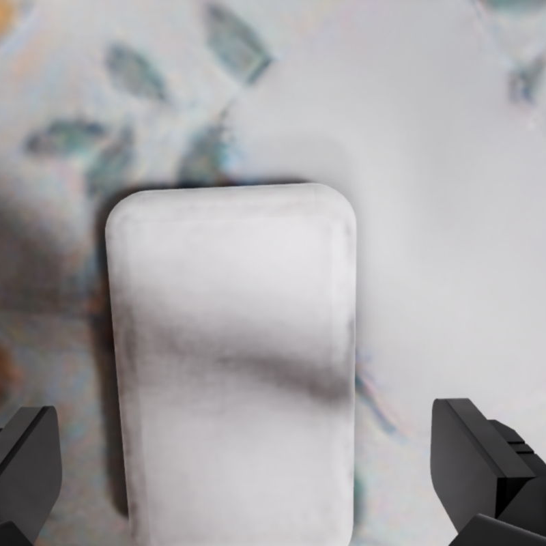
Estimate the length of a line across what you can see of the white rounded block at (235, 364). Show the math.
Real size: about 6.4 cm
Edges: (116, 364), (354, 364)
Size in the image = 354 - 116 = 238 px
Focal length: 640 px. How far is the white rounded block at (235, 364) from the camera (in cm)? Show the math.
Distance from the camera = focal length * real size / size in the image = 640 * 6.4 / 238 = 17.2 cm
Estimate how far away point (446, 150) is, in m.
0.18
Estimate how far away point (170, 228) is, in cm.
16.4
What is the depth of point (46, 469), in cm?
13.9
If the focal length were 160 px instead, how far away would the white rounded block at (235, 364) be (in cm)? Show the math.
Distance from the camera = focal length * real size / size in the image = 160 * 6.4 / 238 = 4.3 cm
